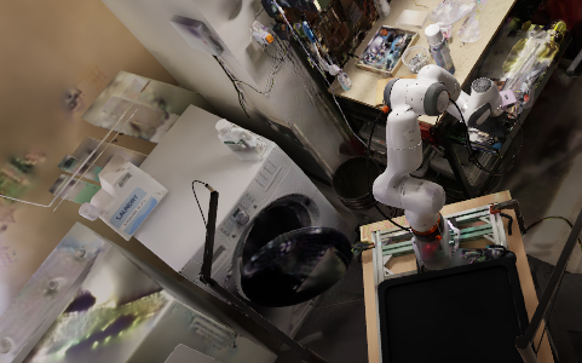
Which one's further back, the black tote at column 422, row 351 or the washing machine door at column 295, row 281? washing machine door
What's the camera's distance to the wooden tray at column 367, row 55? I need it in m. Digits only. 2.59
For the spot at column 109, row 57 and the small white jug at column 237, row 139, whose distance to the camera is larger? spot at column 109, row 57
distance the spot at column 362, row 159 and the large white jug at column 115, row 199
I need it in m. Digits only. 1.21
Could you estimate how far the large white jug at column 115, row 199 is from the camera? I need it in m. Digits only. 2.50
Along the viewing direction, how far away is the spot at column 226, row 338? I need it in m. Digits only. 2.75
I need to know: is the spot at column 177, row 189 over 5 m from the camera? Answer yes or no. No.
